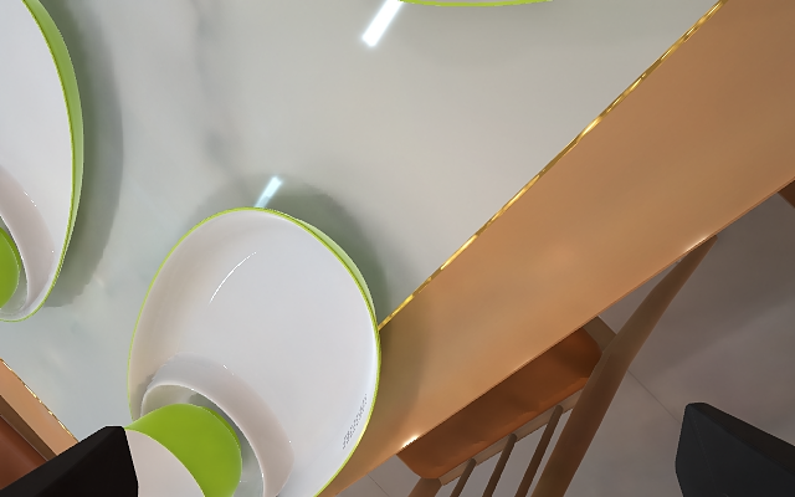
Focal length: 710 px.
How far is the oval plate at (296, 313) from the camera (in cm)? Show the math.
Actual size ≈ 19.1 cm
Edges: (156, 273), (365, 430)
Size in the image = √((365 − 156)² + (430 − 273)²) = 261 px
Depth = focal length × actual size / size in the image = 710 × 19.1 / 261 = 52.0 cm
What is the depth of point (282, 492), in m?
0.600
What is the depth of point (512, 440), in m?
0.897
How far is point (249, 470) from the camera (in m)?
0.632
